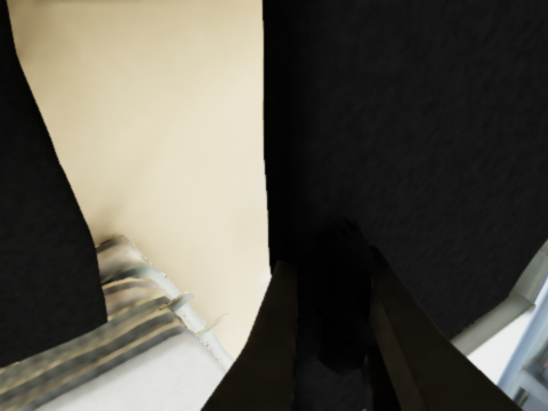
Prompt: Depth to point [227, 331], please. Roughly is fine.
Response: 0.41 metres

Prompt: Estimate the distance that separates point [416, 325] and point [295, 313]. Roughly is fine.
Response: 0.02 metres

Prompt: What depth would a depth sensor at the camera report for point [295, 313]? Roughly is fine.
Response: 0.09 metres

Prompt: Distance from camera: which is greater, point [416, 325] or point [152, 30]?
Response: point [152, 30]

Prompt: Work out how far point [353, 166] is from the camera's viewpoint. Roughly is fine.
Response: 0.10 metres

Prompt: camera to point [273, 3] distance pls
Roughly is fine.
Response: 0.08 metres

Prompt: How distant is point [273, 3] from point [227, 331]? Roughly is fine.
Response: 0.36 metres

